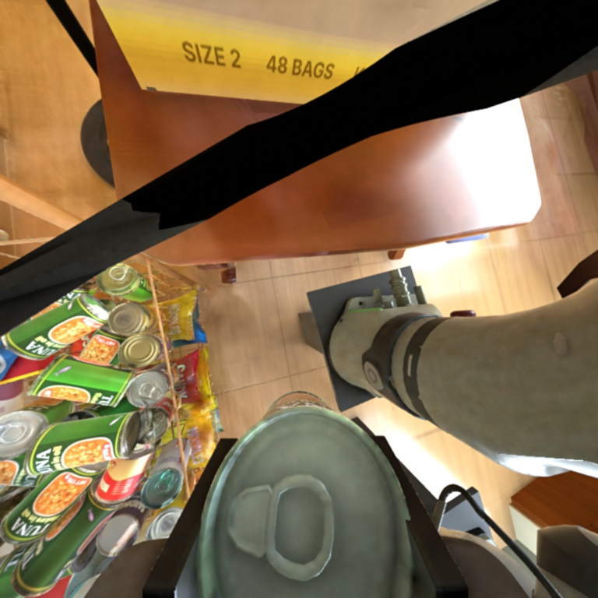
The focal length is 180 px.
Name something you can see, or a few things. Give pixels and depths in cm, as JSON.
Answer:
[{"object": "tuna can", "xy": [85, 448], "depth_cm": 22.4}, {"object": "copper-brown wire rack", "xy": [176, 275], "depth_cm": 45.3}]

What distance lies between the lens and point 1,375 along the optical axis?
0.27m

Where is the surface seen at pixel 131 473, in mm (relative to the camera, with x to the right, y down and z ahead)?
(-240, 249, 265)

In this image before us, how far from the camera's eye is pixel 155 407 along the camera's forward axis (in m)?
0.29

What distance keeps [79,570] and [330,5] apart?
0.84 m

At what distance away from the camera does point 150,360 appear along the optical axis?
0.30 m

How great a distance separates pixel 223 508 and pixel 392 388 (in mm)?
195

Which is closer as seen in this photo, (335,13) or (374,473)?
(374,473)

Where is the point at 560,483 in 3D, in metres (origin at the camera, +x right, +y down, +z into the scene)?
(1.237, 0.872, 0.875)

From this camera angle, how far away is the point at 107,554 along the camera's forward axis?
27.3cm

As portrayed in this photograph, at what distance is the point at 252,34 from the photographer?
0.803 ft

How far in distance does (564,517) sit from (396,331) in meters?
1.44

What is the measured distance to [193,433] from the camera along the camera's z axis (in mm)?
518

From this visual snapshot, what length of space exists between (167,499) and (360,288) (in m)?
0.47

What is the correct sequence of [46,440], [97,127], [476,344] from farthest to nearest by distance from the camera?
[97,127]
[46,440]
[476,344]

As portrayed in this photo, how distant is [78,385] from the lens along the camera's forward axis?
0.24m

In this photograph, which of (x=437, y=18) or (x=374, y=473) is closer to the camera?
(x=374, y=473)

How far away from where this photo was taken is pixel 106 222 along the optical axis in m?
0.01
